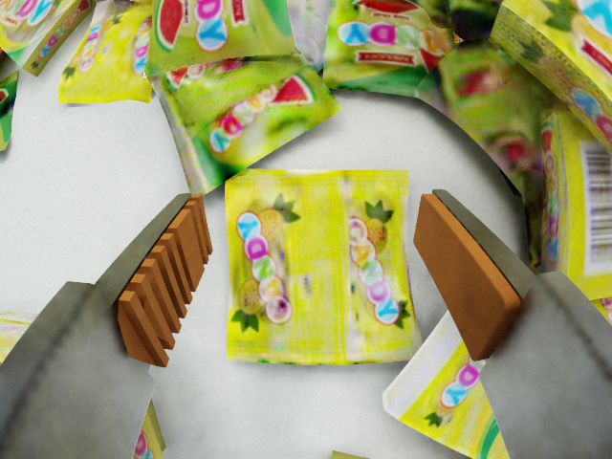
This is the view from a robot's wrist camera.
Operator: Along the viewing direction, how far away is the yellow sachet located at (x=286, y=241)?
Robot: Approximately 8.5 centimetres.
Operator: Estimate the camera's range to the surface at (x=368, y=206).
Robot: Depth: 8.8 centimetres.
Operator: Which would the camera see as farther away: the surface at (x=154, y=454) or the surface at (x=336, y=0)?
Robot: The surface at (x=336, y=0) is the more distant one.
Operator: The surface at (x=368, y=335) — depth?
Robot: The camera is 8.3 centimetres from the surface at (x=368, y=335).
